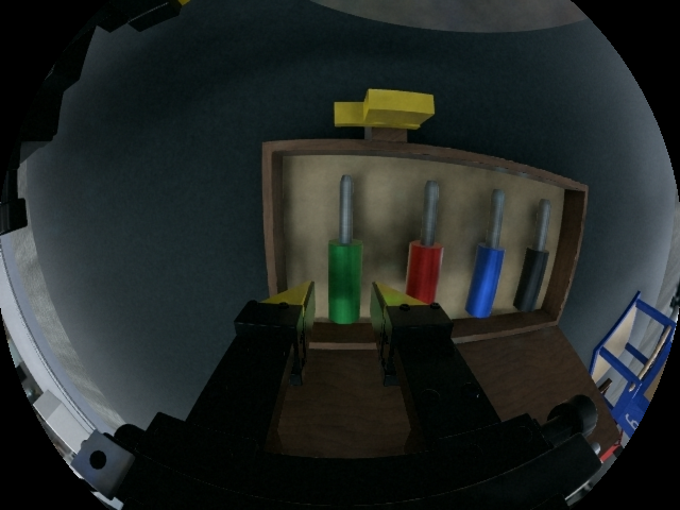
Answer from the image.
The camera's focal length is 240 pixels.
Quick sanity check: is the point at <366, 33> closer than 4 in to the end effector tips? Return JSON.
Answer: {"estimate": false}
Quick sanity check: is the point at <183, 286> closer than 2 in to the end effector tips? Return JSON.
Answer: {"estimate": false}
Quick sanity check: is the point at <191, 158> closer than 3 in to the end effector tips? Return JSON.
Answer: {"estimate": false}
